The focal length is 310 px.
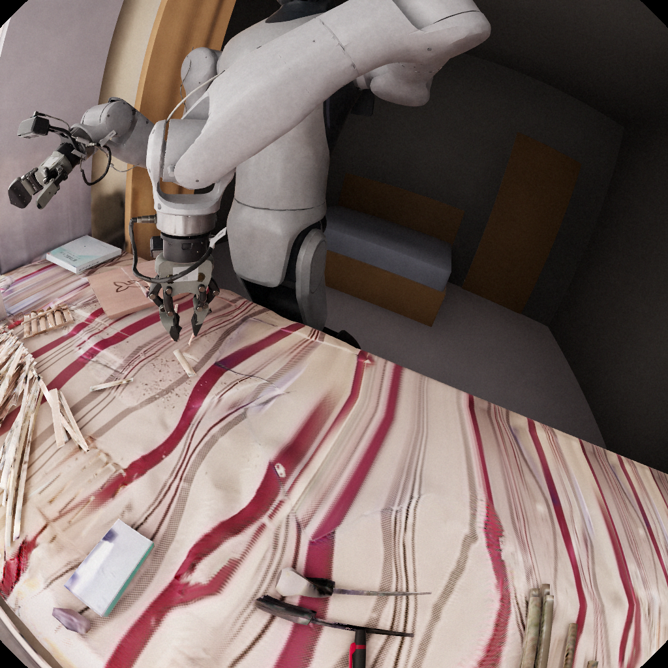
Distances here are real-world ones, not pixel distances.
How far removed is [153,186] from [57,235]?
2.096ft

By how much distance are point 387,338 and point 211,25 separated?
1.982 meters

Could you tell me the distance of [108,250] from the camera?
63.3 cm

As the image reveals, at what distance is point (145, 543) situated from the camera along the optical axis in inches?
7.73

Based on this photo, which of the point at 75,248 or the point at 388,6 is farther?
the point at 75,248

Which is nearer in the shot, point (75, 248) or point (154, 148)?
point (154, 148)

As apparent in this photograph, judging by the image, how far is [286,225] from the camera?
631 mm

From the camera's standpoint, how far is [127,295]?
1.690ft

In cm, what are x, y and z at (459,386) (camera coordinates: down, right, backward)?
(32.9, 78.7, -183.2)

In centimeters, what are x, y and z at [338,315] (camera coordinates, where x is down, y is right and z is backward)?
(-13.3, 3.0, -223.1)

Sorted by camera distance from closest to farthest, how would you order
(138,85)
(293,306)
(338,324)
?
1. (138,85)
2. (293,306)
3. (338,324)

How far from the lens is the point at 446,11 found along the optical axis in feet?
0.543

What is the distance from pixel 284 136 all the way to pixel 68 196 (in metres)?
0.619

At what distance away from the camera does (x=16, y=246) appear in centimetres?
47.9

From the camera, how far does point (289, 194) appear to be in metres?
0.603

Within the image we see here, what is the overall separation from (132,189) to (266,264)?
0.460m

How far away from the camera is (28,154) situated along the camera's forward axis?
0.399m
